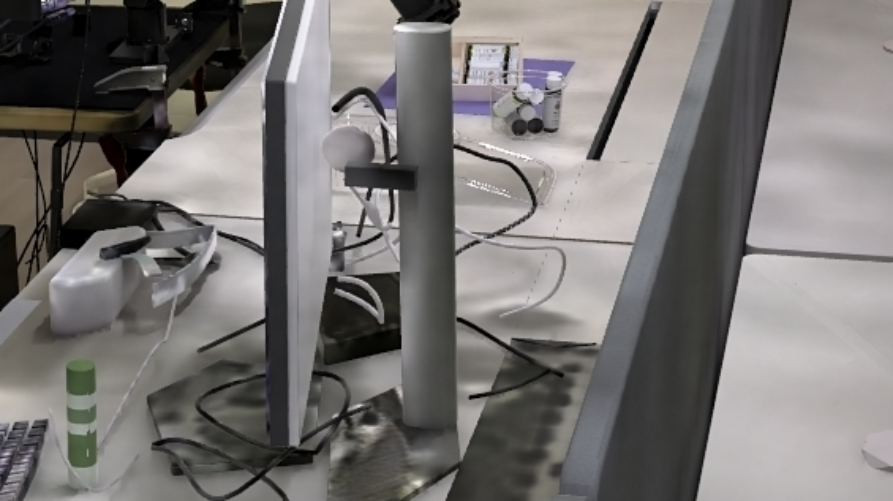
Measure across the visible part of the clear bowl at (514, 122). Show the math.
Real size ~ 10.1 cm
Edge pixels: (490, 104), (562, 104)
Size in the image = 562 - 490 = 72 px
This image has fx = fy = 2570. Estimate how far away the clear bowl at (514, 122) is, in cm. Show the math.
Distance = focal length * real size / size in the image = 2570 * 10.1 / 72 = 360.5 cm
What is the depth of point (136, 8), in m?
3.960
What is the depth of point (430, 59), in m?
2.503
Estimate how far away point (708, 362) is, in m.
2.611
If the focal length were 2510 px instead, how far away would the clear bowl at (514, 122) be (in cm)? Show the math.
Distance = focal length * real size / size in the image = 2510 * 10.1 / 72 = 352.1 cm
